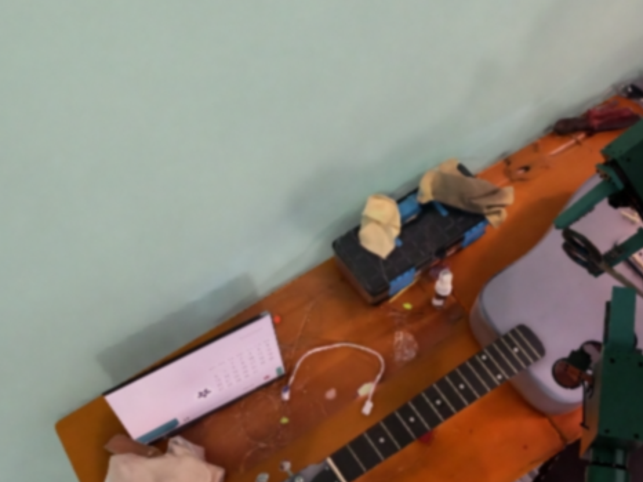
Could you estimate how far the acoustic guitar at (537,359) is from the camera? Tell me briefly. Somewhere near 3.9 ft.
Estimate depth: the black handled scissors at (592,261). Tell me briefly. 3.1 ft or so.
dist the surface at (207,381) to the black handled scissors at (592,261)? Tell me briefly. ~1.8 ft
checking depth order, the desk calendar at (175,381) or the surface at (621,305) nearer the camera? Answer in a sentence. The surface at (621,305) is nearer.
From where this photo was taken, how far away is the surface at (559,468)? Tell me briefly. Looks like 4.8 ft.
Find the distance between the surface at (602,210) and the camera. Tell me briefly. Close to 4.2 ft.
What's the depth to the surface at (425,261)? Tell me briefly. Roughly 4.2 ft from the viewpoint.
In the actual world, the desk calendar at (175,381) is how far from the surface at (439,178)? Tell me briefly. Close to 1.7 ft.
